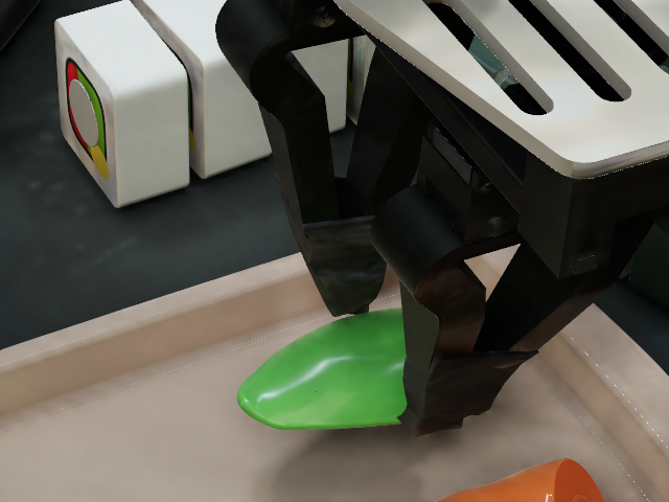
Question: Depth reading at the spot at column 96, row 481? Roughly is fine.
Answer: I'd estimate 53 centimetres.

Question: Say how far the spot at column 282, row 333 is from the white block @ column 127, row 81. Roughly is fine.
Answer: Around 7 centimetres, point to point.

Question: The spot at column 507, row 361 vs the white block @ column 127, row 81: is the first one nearer the camera?
Answer: Yes

Question: Depth to the spot at column 317, row 246, please. Roughly is fine.
Answer: Looks like 53 centimetres.

